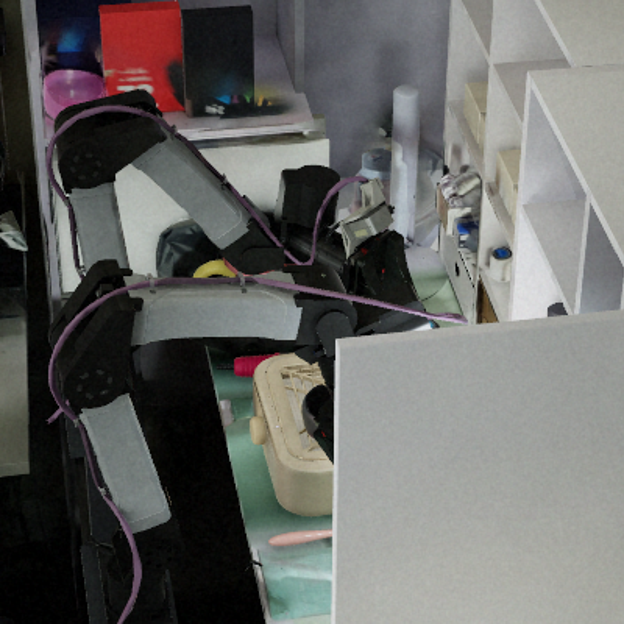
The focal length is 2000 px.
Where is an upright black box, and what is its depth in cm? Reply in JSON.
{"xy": [223, 70], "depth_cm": 267.3}
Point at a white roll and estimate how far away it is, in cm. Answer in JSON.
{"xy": [398, 184], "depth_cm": 285.9}
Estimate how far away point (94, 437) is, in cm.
209.0
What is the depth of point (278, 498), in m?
2.452
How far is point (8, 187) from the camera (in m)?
2.943
